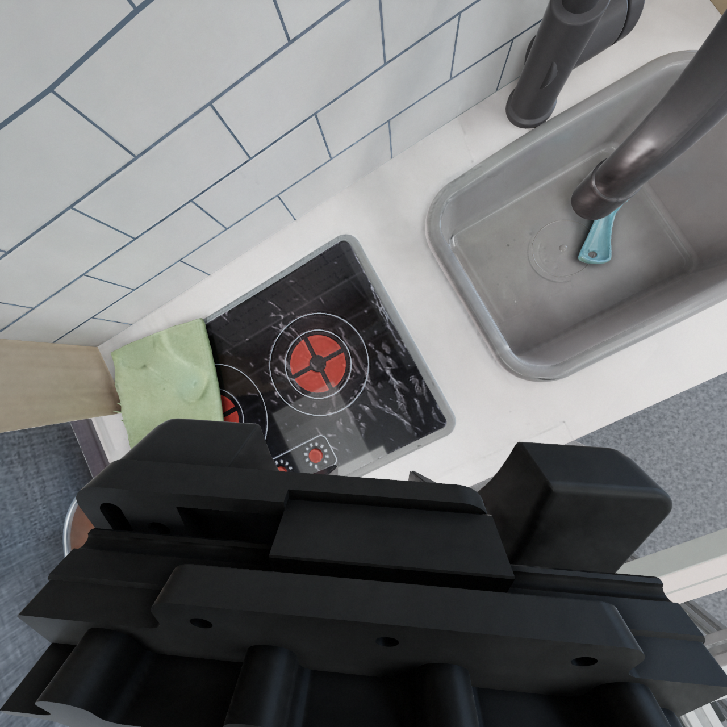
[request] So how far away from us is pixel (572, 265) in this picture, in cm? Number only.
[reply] 27.0
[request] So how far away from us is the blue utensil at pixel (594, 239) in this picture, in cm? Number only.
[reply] 26.4
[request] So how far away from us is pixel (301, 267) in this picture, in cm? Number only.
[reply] 24.4
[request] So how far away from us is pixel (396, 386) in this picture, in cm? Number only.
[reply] 22.8
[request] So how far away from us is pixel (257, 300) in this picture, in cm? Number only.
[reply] 25.0
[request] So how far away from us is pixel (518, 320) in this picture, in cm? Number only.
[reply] 27.7
